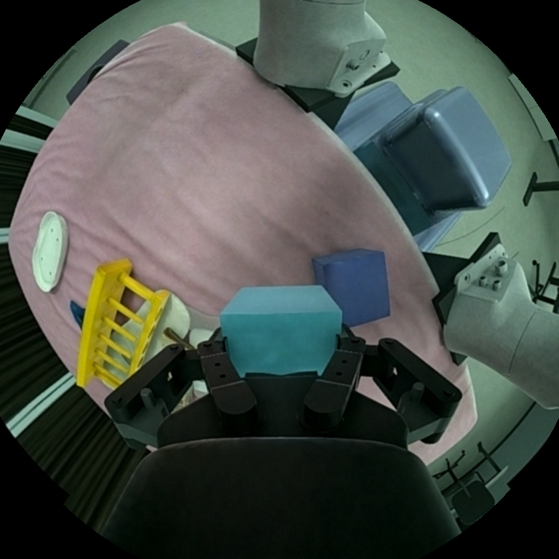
What's the distance to the yellow plastic rack @ 92,346 from the camera position in m? Roughly is fine. Digits only.
=> 0.21
Which is the far one, the surface at 179,373 or the white plastic tray @ 46,255?
=> white plastic tray @ 46,255
Would the surface at 308,79 be farther from the viewpoint than the surface at 66,349?
=> No.
Tell me how far into the scene the surface at 54,263 sits, measured from the camera. (in m) Roughly is fine. Digits only.
=> 0.25
